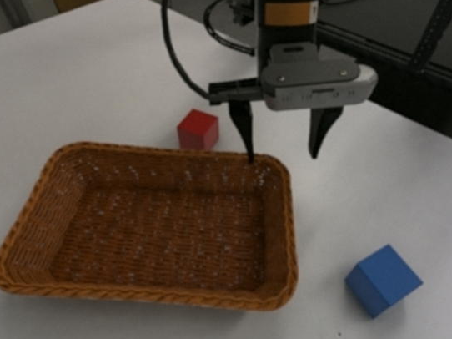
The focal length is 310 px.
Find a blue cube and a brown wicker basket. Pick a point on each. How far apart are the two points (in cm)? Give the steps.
Blue cube: at (374, 283), depth ≈ 31.2 cm
Brown wicker basket: at (278, 279), depth ≈ 31.9 cm
Gap across the image ≈ 9.5 cm
Depth gap = 31.9 - 31.2 = 0.7 cm
Straight-line distance = sqrt(gap across the image^2 + depth gap^2) = sqrt(9.5^2 + 0.7^2) = 9.5 cm
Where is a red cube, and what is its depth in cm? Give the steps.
Location: (200, 124)
Edge pixels: (177, 129), (219, 129)
Size in the image = 219 - 177 = 42 px
True size ≈ 6.6 cm
Distance = focal length * true size / size in the image = 310 * 6.6 / 42 = 48.7 cm
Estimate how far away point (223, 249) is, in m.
0.368
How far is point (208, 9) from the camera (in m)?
0.292
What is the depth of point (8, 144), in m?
0.478
